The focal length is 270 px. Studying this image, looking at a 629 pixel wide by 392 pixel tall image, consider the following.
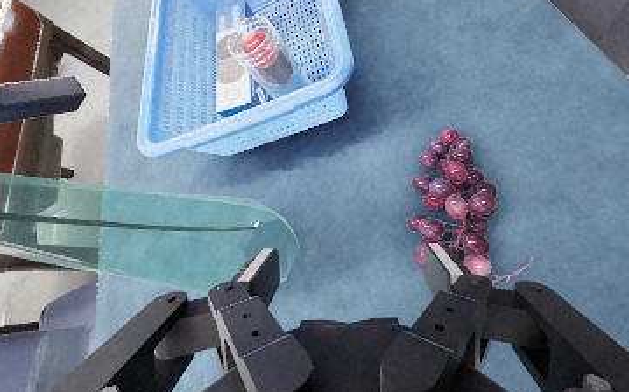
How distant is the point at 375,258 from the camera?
0.285 meters

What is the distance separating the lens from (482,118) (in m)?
0.269

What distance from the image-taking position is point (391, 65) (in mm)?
334

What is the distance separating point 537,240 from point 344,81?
0.752ft

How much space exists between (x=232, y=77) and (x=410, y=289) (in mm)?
344

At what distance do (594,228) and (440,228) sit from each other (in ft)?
0.437

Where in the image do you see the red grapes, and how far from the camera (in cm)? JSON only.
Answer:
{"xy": [480, 188], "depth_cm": 23.0}

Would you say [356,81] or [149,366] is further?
[356,81]

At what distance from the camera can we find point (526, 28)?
0.269 metres

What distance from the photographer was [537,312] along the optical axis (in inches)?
3.05

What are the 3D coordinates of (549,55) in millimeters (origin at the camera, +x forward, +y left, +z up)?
(253, -261, 155)

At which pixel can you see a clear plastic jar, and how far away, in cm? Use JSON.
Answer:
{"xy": [260, 62], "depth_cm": 28.3}

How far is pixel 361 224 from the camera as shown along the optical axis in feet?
0.986

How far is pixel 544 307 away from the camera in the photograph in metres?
0.078

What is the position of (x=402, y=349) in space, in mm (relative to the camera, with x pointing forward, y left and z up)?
(61, -21, -34)

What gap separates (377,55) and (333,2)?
0.357 feet

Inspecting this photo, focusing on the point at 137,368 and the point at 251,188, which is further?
the point at 251,188

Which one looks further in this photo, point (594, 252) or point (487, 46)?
point (487, 46)

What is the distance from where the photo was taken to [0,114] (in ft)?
0.366
